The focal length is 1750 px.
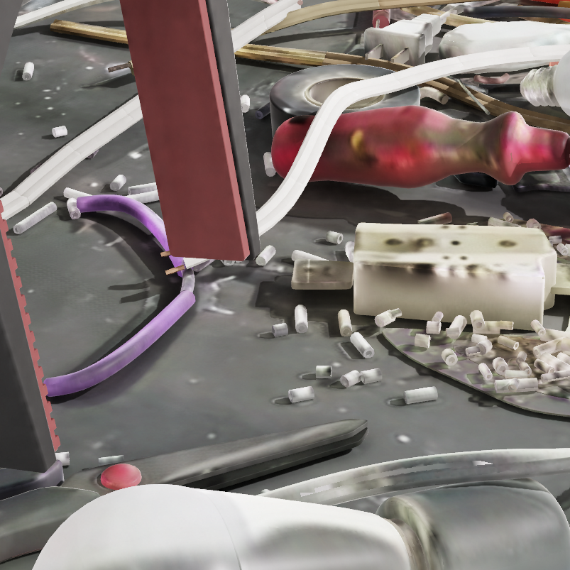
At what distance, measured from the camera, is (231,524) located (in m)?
0.408

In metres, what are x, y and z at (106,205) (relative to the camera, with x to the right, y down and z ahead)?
(-0.070, -0.031, 0.685)

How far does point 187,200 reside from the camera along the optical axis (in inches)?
16.91

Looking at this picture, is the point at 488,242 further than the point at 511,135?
No

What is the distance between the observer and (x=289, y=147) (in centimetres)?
69.3

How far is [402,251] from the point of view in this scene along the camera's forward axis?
0.612 meters

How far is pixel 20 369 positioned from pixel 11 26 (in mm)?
67

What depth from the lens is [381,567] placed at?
0.426m

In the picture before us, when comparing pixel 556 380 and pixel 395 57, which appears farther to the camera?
pixel 395 57

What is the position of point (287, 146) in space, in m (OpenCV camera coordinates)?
(0.001, -0.055, 0.694)

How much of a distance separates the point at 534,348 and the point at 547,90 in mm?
209

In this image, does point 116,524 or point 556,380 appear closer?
point 116,524

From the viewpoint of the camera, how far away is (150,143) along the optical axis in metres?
0.426

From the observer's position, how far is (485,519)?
44.1 cm

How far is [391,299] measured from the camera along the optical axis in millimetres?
609

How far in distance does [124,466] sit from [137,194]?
0.200 meters
